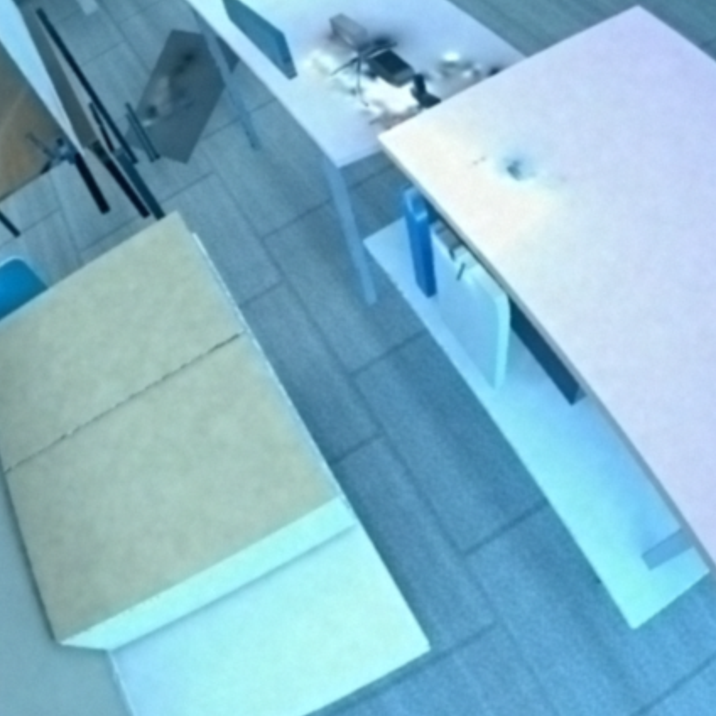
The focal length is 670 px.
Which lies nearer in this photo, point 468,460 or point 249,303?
point 468,460

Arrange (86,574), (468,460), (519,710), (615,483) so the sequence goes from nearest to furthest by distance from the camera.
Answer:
1. (86,574)
2. (615,483)
3. (519,710)
4. (468,460)

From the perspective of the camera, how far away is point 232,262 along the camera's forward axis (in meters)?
1.790

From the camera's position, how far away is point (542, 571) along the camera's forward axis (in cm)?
131.7

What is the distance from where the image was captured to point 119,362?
0.838 m

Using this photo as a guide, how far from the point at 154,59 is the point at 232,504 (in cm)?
213.9

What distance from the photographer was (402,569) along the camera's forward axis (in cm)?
136.6

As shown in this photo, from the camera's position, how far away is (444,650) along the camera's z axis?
4.190 feet

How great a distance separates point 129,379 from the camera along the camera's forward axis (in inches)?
32.45

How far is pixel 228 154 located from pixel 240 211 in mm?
250

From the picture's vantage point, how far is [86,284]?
2.976ft

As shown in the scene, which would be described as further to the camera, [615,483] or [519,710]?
[519,710]

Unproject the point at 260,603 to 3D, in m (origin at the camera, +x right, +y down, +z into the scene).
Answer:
(-0.118, 0.316, 0.807)

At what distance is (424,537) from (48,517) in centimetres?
84.8

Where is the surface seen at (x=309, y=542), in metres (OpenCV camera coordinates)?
(-0.057, 0.230, 0.805)

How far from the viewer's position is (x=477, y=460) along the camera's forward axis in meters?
1.447

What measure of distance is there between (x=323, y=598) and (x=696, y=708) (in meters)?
0.924

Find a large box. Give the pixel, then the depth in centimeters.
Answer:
(186,411), 79.1 centimeters
